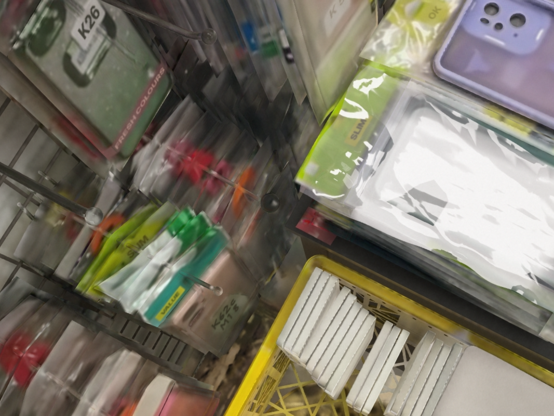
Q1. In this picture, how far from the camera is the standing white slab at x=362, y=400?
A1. About 56 cm.

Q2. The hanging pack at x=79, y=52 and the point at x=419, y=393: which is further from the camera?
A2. The point at x=419, y=393.

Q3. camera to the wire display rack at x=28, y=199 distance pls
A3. About 61 cm.

